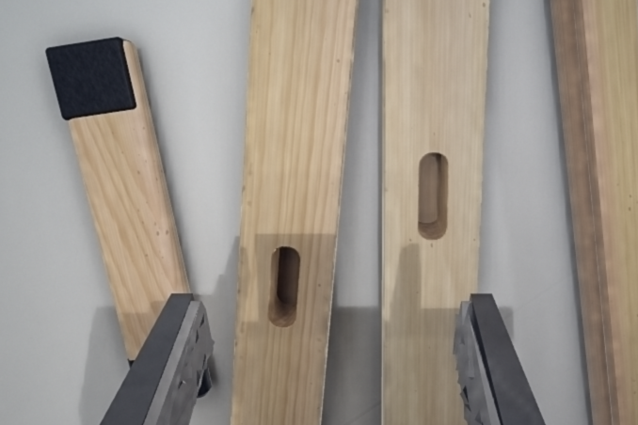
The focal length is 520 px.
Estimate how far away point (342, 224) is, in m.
0.204
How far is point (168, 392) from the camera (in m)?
0.088
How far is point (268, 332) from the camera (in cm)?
19.0
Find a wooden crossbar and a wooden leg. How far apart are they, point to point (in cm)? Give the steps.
Wooden crossbar: pixel (149, 230), depth ≈ 19.3 cm
Wooden leg: pixel (287, 244), depth ≈ 18.3 cm
Gap in the image plane ≈ 5.3 cm
Depth gap = 19.3 - 18.3 = 1.0 cm
Total distance = sqrt(gap in the image plane^2 + depth gap^2) = sqrt(5.3^2 + 1.0^2) = 5.4 cm
